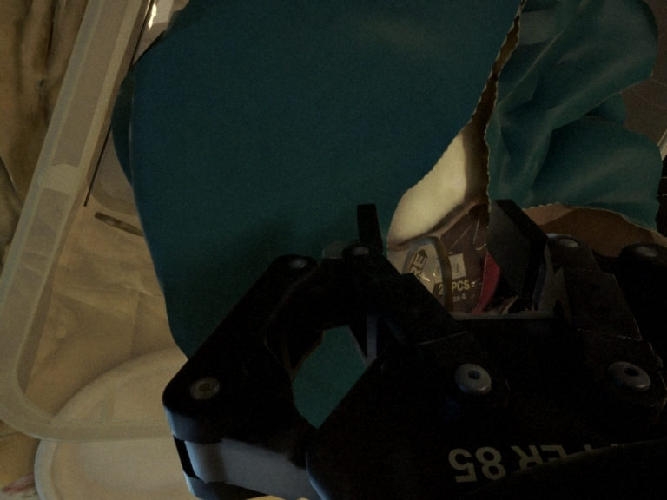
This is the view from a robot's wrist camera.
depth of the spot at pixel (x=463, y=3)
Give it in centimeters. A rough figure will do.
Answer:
15 centimeters
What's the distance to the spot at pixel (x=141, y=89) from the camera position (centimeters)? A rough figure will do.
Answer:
17 centimeters
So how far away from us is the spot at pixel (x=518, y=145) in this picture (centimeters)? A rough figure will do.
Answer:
25 centimeters
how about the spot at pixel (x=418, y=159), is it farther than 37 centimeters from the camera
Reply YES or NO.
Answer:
NO
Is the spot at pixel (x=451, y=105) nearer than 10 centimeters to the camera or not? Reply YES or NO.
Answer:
NO
